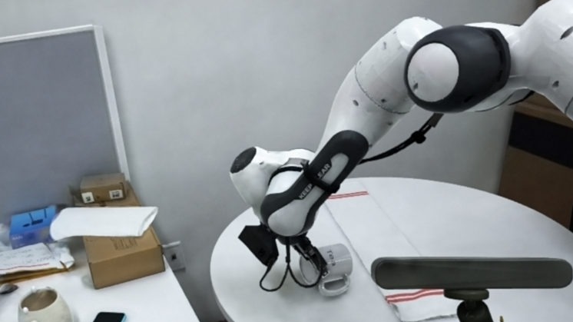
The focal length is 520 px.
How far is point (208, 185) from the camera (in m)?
1.852
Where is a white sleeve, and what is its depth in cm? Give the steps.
Location: (113, 226)
Endpoints: (50, 225), (153, 219)
Size in pixels = √((153 - 50)² + (225 - 219)²) = 103 px
Actual size ≈ 28.6 cm
Distance from the camera = focal length × actual size / size in pixels = 520 × 28.6 / 103 = 144.4 cm
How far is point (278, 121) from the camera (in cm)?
183.5
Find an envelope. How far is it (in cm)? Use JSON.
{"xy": [38, 262], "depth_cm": 138.3}
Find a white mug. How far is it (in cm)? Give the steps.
Location: (341, 261)
Endpoints: (333, 244), (336, 294)
Size in pixels = √((336 - 333)² + (294 - 244)²) = 50 px
Actual size ≈ 11.8 cm
Distance from the camera = focal length × actual size / size in pixels = 520 × 11.8 / 50 = 122.7 cm
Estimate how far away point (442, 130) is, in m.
2.098
